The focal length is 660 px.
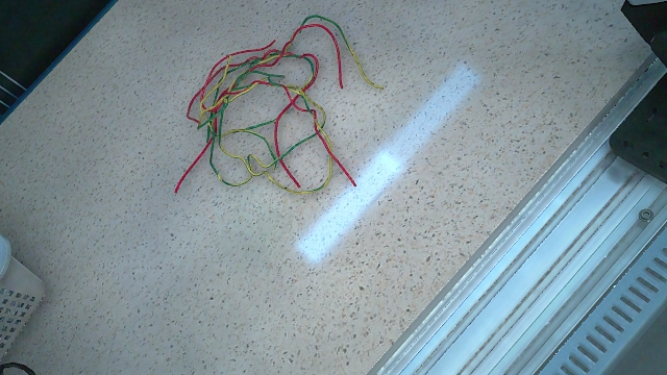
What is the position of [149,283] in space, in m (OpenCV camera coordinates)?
(-0.214, 0.112, 0.771)

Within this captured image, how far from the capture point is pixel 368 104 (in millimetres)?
754

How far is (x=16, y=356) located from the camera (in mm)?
805

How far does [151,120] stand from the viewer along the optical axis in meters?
0.883

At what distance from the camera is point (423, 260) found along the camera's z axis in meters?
0.650

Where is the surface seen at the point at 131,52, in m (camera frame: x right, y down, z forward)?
(-0.291, -0.195, 0.957)

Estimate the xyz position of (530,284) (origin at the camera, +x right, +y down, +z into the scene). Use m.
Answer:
(0.179, 0.088, 0.602)

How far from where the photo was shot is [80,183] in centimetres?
88.6

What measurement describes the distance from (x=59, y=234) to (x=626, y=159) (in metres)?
0.678

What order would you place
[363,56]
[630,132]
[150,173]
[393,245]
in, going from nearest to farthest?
[630,132] → [393,245] → [363,56] → [150,173]

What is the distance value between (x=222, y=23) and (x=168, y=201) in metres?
0.264

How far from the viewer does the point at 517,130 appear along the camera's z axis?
26.32 inches

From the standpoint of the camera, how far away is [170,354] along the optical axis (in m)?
0.720

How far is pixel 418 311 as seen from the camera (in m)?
0.631

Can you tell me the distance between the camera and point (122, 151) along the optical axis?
880mm

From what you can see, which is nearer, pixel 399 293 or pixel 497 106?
pixel 399 293

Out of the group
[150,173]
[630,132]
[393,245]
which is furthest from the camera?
[150,173]

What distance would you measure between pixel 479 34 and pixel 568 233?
0.252 meters

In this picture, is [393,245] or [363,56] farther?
[363,56]

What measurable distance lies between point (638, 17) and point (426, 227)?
269 millimetres

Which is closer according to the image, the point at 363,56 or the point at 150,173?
the point at 363,56

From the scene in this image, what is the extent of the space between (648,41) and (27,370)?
608 mm

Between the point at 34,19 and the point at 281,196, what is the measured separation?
0.519 m
